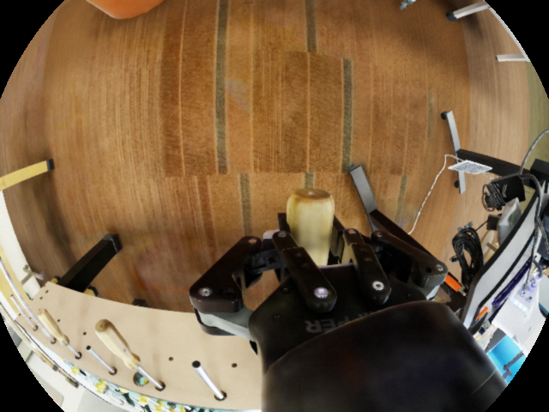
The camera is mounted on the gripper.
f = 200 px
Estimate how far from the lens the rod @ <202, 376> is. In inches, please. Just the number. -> 9.2
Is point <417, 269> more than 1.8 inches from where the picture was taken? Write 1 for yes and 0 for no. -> 1
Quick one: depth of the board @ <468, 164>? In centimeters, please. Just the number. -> 53.7
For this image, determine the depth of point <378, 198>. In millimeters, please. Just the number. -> 1049
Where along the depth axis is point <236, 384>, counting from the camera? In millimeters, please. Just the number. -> 328
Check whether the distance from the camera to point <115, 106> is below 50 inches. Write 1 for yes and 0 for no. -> 1
